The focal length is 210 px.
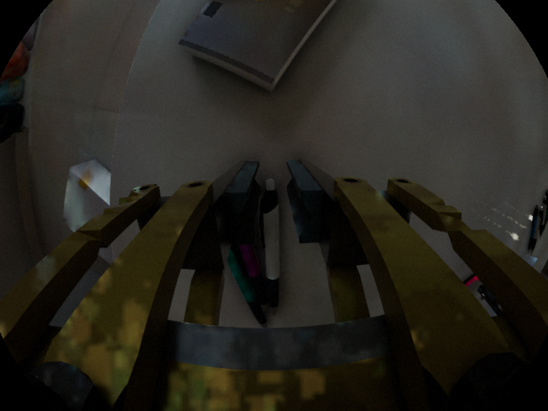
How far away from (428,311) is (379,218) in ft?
0.068

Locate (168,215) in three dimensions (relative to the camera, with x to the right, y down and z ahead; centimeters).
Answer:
(-2.0, 0.2, 3.6)

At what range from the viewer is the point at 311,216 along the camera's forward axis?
7.1 cm

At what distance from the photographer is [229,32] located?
0.293 ft

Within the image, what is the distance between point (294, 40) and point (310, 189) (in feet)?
0.301

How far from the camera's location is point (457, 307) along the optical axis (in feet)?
0.042

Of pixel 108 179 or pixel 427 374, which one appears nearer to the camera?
pixel 427 374

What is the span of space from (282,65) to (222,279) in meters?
0.110

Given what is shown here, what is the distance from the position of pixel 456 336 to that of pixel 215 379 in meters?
0.021

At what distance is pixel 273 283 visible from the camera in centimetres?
16.8

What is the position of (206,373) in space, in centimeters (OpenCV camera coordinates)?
(-0.6, 1.5, 1.4)

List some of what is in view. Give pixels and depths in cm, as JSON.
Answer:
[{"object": "green pen", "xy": [233, 260], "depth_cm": 16.0}, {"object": "white pen", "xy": [264, 209], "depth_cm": 14.6}, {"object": "purple pen", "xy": [249, 250], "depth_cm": 15.7}]

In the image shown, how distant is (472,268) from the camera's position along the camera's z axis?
2.1 cm

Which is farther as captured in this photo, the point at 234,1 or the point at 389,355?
the point at 234,1

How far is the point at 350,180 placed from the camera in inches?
2.31

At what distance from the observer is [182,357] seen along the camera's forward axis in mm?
15

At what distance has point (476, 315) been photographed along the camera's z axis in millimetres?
11

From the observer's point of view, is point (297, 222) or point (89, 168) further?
point (89, 168)
